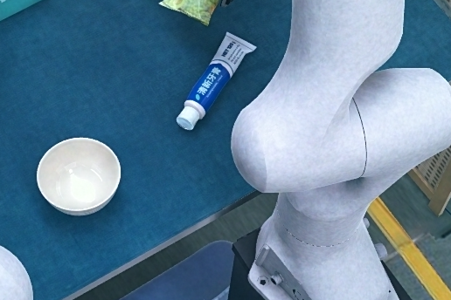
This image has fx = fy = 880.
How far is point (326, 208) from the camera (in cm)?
103.1
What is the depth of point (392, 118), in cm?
92.0
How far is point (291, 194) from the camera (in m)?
1.054
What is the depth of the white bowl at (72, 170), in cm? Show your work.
Real size ≈ 11.9 cm
Opposite edges: (36, 176), (120, 176)
Size in pixels = 120 − 36 = 84 px
Distance = focal length × real size / size in pixels = 880 × 11.9 / 84 = 124.7 cm
